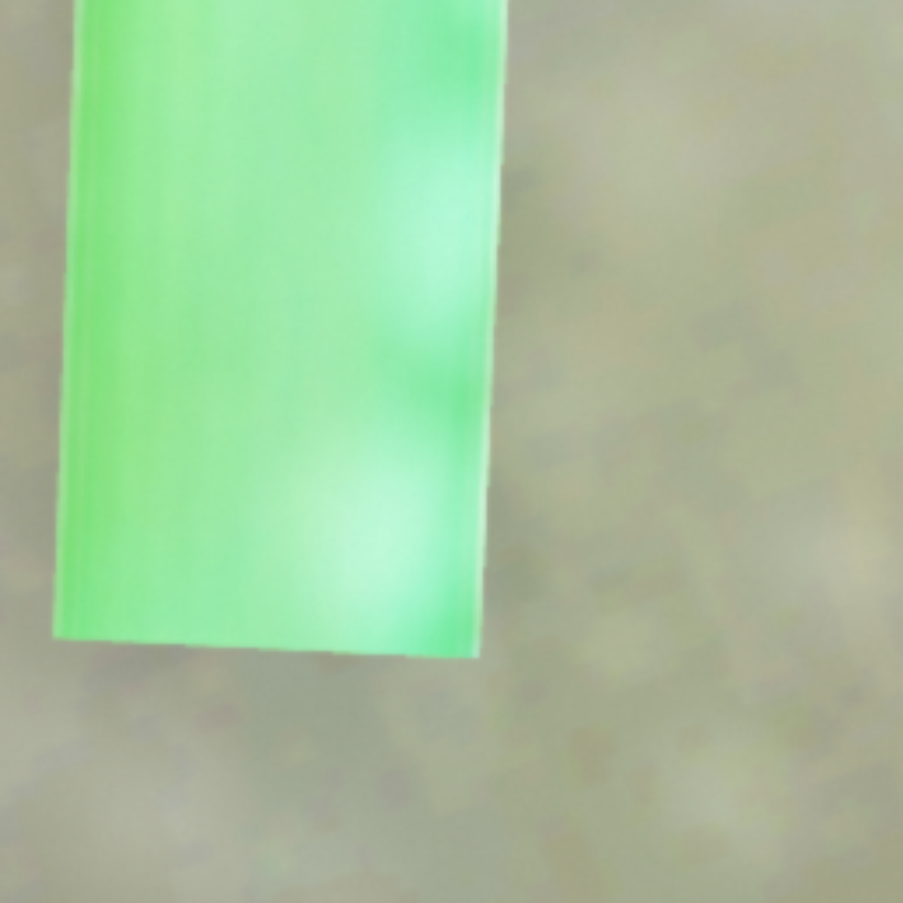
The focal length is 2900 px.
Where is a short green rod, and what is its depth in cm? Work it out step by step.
Pixel: (201, 131)
Endpoints: (63, 313), (493, 328)
Apparent size = √((493 − 63)² + (328 − 313)²) = 430 px
Real size ≈ 3.0 cm
Distance from the camera = focal length × real size / apparent size = 2900 × 3.0 / 430 = 20.2 cm
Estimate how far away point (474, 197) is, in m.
0.20
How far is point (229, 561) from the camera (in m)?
0.19
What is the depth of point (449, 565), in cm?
20.2
